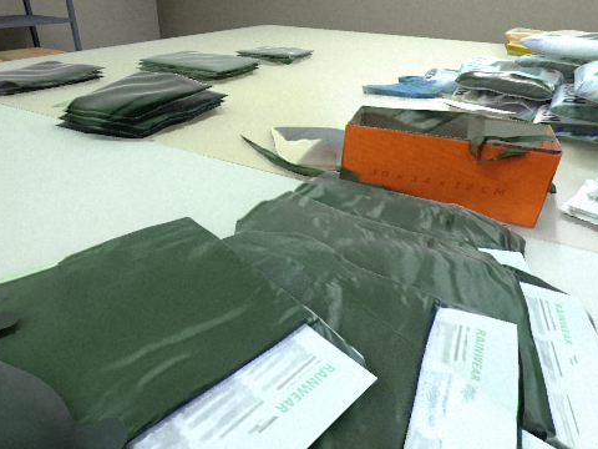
Input: Estimate the distance from the camera to the blue cloth at column 414, row 85. (Unit: m) Answer in a sentence.
Output: It's roughly 1.365 m from the lens.
Input: Which lies at a shorter distance from the camera: the rainwear pack at column 545, row 87 or the folded dark green garment at column 128, row 99? Reply in plain English.
Output: The folded dark green garment, by the look of it.
Input: Estimate the distance from the camera to the spot at pixel column 113, row 326. (Unit: m) Tell me briefly.
Output: 0.386 m, roughly.
Input: camera to the spot at pixel column 208, row 65 distance pls
(Unit: m) Tell me briefly.
Output: Approximately 1.388 m.
Input: The spot at pixel column 513, row 51 vs the spot at pixel column 201, row 334: how much deeper into the scene is the first? (Unit: m) Tell me briefly.
Output: by 1.794 m
Input: Could you estimate how far the spot at pixel column 31, row 155 is from the camera? (Unit: m) Answer in a sentence.
Output: Its depth is about 0.788 m.
Input: Of the spot at pixel column 20, row 293 and the spot at pixel column 528, row 59, which one is farther from the camera? Answer in a sentence.
Output: The spot at pixel column 528, row 59, it's more distant.
